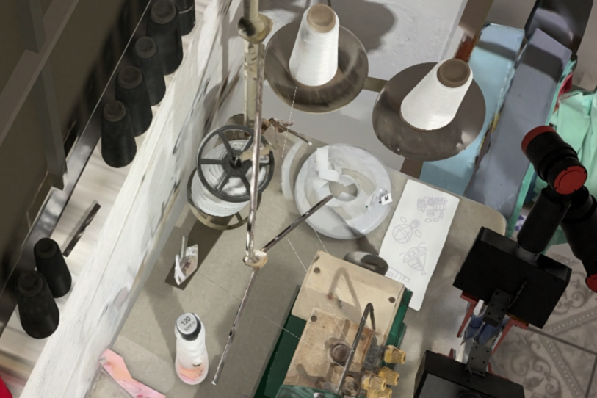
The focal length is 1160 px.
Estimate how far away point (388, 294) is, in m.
1.74
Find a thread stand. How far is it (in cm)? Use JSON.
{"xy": [392, 123], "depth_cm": 163.2}
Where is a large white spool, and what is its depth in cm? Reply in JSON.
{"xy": [217, 199], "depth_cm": 174.3}
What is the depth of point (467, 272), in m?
1.66
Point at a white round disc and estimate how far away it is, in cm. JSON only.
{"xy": [338, 161], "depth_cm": 196.1}
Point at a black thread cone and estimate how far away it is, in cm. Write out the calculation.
Position in the image: (120, 134)
Opposite edges: (101, 134), (133, 133)
Apparent span = √((133 − 101)² + (134 − 133)²) = 32 px
Actual span ≈ 4.1 cm
Distance from the camera = focal length × actual span / apparent span = 1160 × 4.1 / 32 = 148.6 cm
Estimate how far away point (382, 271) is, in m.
1.79
